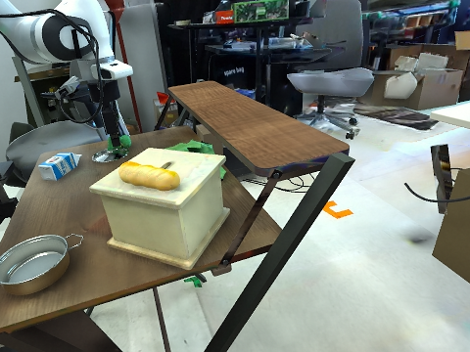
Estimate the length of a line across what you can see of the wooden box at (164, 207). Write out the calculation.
Actual size ≈ 20.4 cm
Edge pixels: (102, 201), (228, 215)
Size in the image = √((228 - 102)² + (215 - 201)²) = 127 px
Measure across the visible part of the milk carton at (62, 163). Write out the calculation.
Actual size ≈ 10.1 cm
Edge pixels: (42, 176), (78, 154)
Size in the image = √((78 - 42)² + (176 - 154)²) = 42 px
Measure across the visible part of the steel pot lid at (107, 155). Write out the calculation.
Actual size ≈ 9.8 cm
Edge pixels: (93, 156), (128, 154)
Size in the image = √((128 - 93)² + (156 - 154)²) = 35 px
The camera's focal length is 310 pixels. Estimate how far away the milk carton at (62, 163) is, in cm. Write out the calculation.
Distance = focal length × actual size / size in the image = 310 × 10.1 / 42 = 74.5 cm
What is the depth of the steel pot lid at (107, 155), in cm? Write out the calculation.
Distance = focal length × actual size / size in the image = 310 × 9.8 / 35 = 86.8 cm
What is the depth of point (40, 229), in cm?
55.0
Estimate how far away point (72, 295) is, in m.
0.405
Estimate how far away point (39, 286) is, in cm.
41.1
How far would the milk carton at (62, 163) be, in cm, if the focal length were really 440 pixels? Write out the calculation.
Distance = focal length × actual size / size in the image = 440 × 10.1 / 42 = 105.8 cm
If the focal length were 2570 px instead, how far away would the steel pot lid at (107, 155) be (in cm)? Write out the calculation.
Distance = focal length × actual size / size in the image = 2570 × 9.8 / 35 = 719.6 cm
